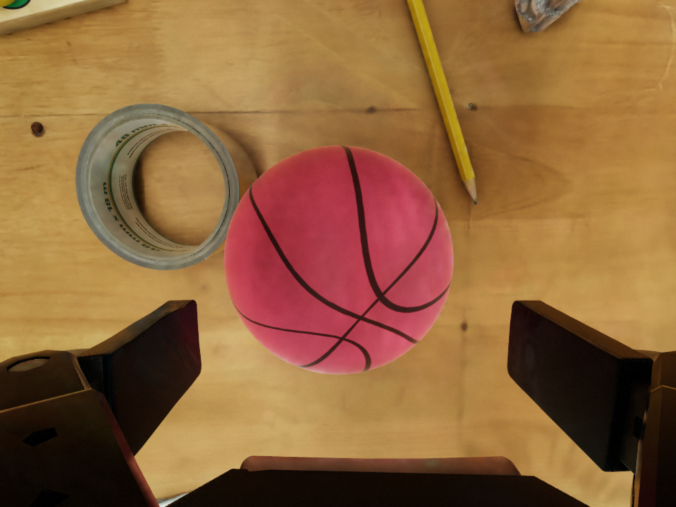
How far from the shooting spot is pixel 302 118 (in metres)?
0.246

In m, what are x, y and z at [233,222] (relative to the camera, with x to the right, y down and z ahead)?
(-0.049, -0.014, 0.173)

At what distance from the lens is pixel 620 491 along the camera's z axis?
298mm

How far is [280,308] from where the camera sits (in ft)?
0.495

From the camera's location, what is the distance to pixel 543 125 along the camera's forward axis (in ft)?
0.818

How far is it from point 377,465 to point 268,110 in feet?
0.793

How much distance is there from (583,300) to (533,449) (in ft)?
0.405

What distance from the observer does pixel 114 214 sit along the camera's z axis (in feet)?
0.727

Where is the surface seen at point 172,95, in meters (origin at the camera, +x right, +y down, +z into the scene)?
(-0.108, -0.103, 0.243)

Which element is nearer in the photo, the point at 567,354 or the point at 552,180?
the point at 567,354

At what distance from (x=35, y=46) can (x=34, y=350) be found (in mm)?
208

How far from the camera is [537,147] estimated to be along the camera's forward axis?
0.826ft

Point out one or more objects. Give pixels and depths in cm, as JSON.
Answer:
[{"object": "yellow pencil", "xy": [453, 122], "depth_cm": 24.1}, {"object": "gray tape", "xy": [100, 193], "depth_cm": 21.3}, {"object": "pink basketball", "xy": [331, 267], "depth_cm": 14.2}]

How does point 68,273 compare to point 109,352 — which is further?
point 68,273

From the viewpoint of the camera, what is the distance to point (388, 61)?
241 mm

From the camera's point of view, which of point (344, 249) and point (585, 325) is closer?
point (585, 325)

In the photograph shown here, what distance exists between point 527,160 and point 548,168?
1.6cm

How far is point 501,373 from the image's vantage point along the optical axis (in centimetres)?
27.9
